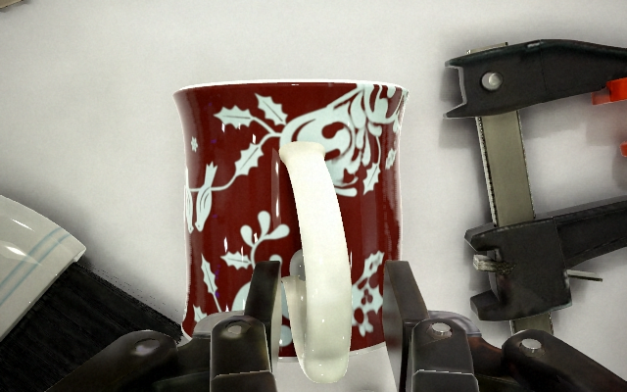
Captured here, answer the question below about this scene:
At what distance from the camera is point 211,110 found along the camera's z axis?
193 mm

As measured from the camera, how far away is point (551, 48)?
25.3cm

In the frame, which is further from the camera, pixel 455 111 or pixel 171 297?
pixel 171 297

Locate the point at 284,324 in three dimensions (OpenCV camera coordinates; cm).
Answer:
(-1.0, 4.3, 19.1)

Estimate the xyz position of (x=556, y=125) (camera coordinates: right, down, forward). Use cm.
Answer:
(11.6, -3.3, 27.4)

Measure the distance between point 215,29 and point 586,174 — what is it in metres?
0.190

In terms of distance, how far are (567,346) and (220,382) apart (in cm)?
7.2

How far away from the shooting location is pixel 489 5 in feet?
0.880

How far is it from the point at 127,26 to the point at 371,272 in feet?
0.542

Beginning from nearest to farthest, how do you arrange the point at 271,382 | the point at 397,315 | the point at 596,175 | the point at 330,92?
the point at 271,382
the point at 397,315
the point at 330,92
the point at 596,175

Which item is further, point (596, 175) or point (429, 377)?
point (596, 175)

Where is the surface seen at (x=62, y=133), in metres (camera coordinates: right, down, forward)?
(-0.120, -0.030, 0.274)

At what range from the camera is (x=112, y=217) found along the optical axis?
0.278 m

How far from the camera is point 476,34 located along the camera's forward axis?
0.270 m

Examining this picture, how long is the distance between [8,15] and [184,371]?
0.729ft

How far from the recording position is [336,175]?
19.1 centimetres

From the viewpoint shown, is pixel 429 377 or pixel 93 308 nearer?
pixel 429 377

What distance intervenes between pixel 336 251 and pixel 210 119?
7.1 centimetres

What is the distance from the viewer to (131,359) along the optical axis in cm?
11.7

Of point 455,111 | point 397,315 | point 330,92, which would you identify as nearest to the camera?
point 397,315

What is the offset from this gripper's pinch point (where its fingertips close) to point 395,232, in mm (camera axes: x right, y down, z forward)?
(25, -15, 37)

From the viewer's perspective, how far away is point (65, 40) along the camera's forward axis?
0.269 metres

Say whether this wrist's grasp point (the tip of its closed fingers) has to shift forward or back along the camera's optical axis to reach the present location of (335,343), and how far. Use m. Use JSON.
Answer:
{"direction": "back", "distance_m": 0.021}

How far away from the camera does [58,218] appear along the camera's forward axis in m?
0.278

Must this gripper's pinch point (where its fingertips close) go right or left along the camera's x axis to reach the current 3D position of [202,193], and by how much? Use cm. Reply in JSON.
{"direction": "left", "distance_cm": 4.4}

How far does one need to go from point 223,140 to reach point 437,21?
0.434ft

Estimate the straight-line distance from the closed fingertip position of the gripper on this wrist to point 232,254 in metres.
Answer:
0.039
